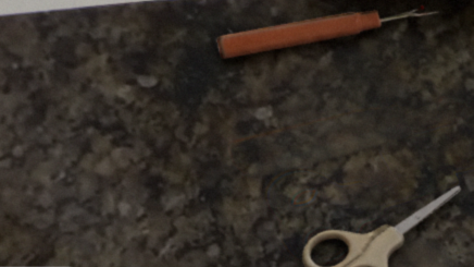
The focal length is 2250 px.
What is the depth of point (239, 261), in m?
1.33
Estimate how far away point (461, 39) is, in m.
1.41
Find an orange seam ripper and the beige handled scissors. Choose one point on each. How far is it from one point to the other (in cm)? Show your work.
Orange seam ripper: at (239, 39), depth ≈ 141.6 cm
Beige handled scissors: at (386, 235), depth ≈ 131.7 cm
Gap in the image plane ≈ 14.3 cm
Depth gap = 141.6 - 131.7 = 9.9 cm
Straight-line distance = √(gap in the image plane² + depth gap²) = √(14.3² + 9.9²) = 17.4 cm
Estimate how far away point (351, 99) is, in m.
1.39
